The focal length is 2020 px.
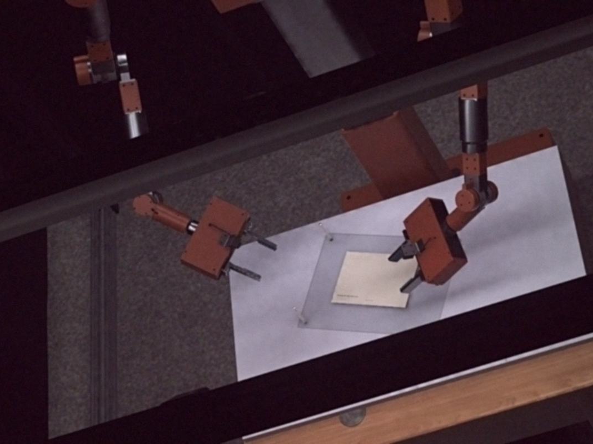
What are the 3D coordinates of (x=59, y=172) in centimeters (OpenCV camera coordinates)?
(-36.9, -7.7, 314.1)

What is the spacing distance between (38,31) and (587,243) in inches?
59.85

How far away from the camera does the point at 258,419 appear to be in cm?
272.0

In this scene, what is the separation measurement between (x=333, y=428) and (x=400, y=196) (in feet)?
1.885

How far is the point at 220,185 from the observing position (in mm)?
5703

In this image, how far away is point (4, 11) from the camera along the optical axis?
521.2 centimetres

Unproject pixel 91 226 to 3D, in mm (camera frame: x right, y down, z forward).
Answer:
(-582, 13, 5739)

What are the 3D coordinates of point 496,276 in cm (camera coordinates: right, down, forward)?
(42.9, 11.7, 432.5)

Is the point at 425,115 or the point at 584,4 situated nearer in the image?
the point at 584,4

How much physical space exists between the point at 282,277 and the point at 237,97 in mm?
1155

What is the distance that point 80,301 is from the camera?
5.674 m

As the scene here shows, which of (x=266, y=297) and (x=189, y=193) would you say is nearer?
(x=266, y=297)

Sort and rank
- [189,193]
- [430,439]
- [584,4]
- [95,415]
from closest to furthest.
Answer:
[584,4] < [430,439] < [95,415] < [189,193]

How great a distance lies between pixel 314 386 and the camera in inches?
105.77

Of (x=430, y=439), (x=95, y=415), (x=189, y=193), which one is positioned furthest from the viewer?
(x=189, y=193)

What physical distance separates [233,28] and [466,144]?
1.469 meters

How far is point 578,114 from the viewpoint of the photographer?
210.54 inches

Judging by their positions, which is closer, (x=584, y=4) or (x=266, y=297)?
(x=584, y=4)

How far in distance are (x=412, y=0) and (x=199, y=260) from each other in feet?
4.329

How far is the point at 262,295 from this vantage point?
14.909 feet

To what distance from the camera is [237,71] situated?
553.0 centimetres

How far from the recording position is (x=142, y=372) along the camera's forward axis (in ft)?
17.895

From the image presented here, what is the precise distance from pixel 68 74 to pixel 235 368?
90.7cm
